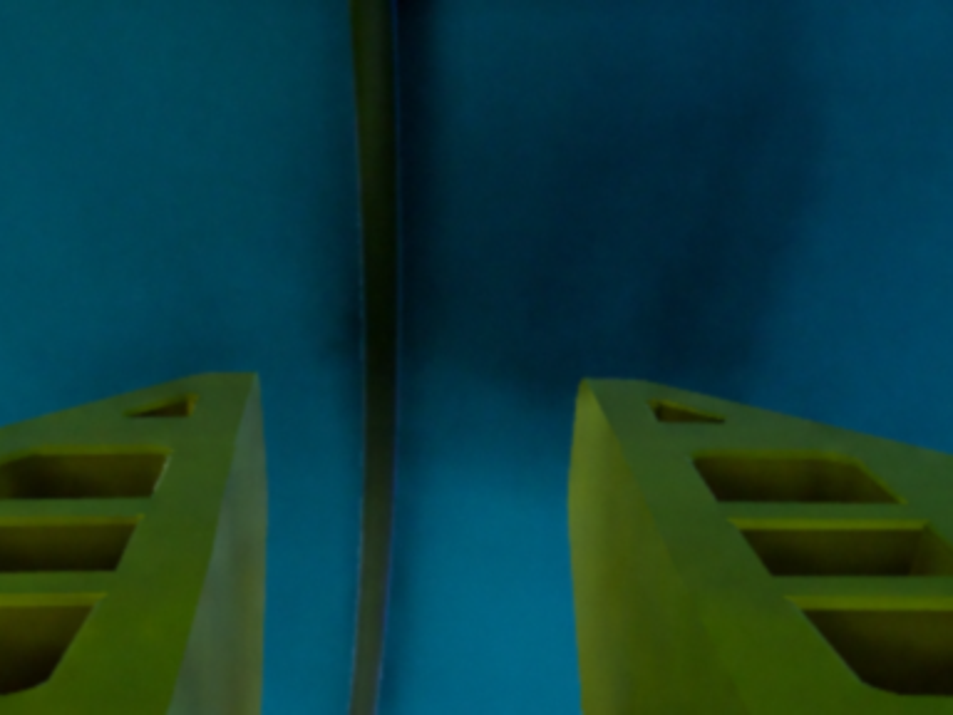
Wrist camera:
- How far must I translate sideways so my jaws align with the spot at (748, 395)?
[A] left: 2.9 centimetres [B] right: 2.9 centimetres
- B
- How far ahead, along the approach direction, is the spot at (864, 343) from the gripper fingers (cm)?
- 0.6 centimetres
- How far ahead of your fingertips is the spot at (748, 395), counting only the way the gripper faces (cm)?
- 0.7 centimetres
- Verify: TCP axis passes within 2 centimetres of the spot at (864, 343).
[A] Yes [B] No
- B
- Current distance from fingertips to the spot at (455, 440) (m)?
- 0.010 metres
